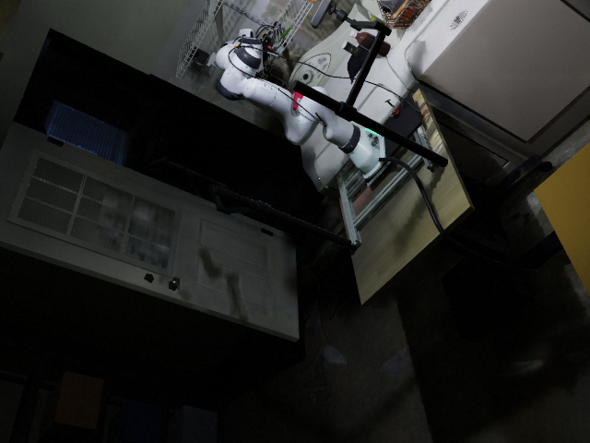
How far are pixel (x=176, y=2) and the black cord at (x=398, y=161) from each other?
The real-world distance between pixel (x=176, y=2) and the black cord at (x=398, y=161) is approximately 1.60m.
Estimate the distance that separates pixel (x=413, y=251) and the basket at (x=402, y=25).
Pixel (x=413, y=251) and the basket at (x=402, y=25) are 1.02m apart.
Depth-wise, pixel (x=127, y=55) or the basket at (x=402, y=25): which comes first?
Comparing how far pixel (x=127, y=55) and the basket at (x=402, y=25) are from the camera, the nearer is the basket at (x=402, y=25).
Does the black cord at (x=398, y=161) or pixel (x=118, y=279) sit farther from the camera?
Looking at the black cord at (x=398, y=161) and pixel (x=118, y=279), the one further back is pixel (x=118, y=279).
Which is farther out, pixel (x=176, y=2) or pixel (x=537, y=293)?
Checking pixel (x=176, y=2) against pixel (x=537, y=293), the farther from the camera turns out to be pixel (x=176, y=2).
